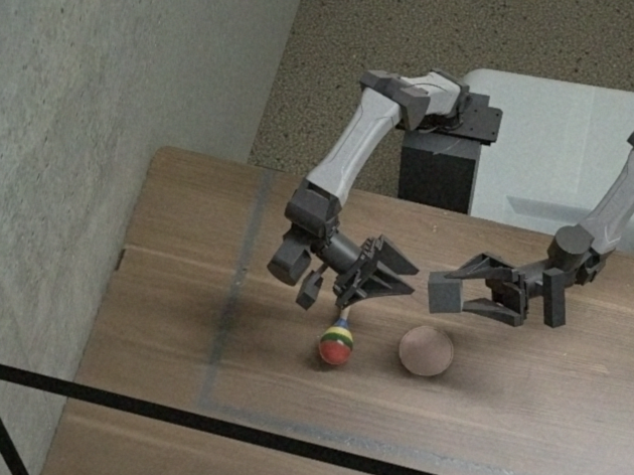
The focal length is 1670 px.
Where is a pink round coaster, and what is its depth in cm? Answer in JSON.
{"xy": [425, 344], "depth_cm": 290.5}
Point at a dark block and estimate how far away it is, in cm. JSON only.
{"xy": [441, 300], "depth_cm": 269.1}
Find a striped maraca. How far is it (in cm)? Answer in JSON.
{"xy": [332, 342], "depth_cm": 285.2}
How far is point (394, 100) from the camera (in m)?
2.629
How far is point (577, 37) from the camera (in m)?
4.150
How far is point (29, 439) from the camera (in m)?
2.725
